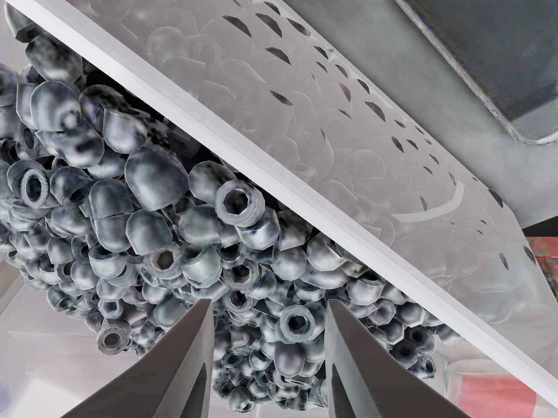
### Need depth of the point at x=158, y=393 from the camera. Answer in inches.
3 in

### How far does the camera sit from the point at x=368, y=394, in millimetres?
71 mm

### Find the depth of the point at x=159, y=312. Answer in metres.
0.21 m

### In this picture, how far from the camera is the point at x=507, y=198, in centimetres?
28 cm

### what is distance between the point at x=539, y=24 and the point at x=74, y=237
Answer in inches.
9 in

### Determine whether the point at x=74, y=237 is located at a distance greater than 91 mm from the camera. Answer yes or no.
Yes

